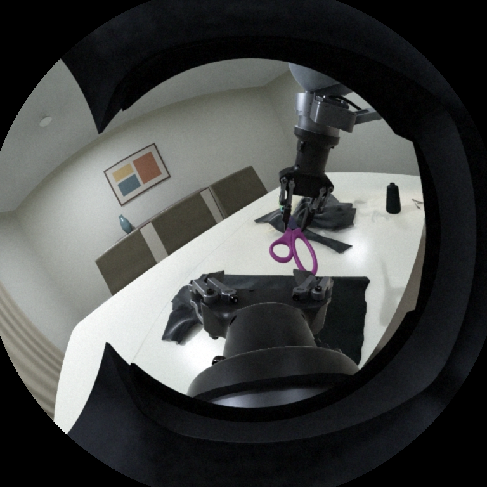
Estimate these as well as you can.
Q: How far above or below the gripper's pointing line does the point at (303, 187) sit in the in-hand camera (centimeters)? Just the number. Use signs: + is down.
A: -12.0
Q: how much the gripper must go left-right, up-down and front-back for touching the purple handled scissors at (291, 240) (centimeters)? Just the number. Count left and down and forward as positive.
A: [-6.5, -2.9, 10.0]
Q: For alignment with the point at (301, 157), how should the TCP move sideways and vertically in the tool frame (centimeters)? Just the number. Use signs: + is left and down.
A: [-6.3, -15.9]
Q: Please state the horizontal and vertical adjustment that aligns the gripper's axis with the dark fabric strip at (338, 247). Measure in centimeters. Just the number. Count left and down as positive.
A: [-27.1, 1.8]
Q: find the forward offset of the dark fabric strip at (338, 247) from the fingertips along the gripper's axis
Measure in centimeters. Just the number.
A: 29.0
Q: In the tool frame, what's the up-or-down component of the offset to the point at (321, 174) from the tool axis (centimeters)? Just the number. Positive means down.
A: -13.8
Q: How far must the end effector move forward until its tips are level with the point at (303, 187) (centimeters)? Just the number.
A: 5.1
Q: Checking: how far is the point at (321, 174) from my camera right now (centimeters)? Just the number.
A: 23.8
